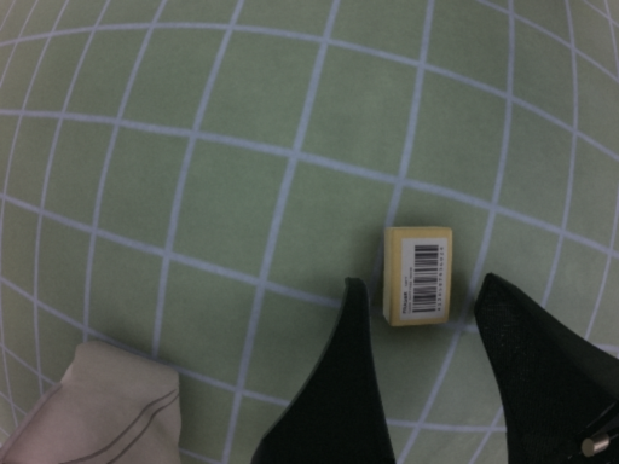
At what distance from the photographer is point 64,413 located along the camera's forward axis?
63mm

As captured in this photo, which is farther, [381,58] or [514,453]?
[381,58]

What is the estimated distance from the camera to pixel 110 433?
0.070 metres

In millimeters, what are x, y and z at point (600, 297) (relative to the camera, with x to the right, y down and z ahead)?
(144, 33, 109)

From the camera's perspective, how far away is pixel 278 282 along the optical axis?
115 millimetres

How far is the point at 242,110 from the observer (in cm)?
11.3

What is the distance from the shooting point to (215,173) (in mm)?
114

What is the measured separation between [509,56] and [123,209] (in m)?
0.179

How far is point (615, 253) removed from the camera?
10.8 centimetres

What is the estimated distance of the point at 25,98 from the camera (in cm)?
11.7

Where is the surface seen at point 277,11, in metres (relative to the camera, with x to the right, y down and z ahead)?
(-0.013, -0.092, 0.110)

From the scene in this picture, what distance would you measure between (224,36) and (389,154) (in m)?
0.083

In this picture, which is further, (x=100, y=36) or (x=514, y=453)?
(x=100, y=36)

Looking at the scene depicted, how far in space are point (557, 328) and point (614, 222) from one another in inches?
3.77

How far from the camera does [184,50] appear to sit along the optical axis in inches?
4.43

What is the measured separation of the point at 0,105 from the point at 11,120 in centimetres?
2.2

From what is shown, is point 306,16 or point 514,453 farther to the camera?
point 306,16
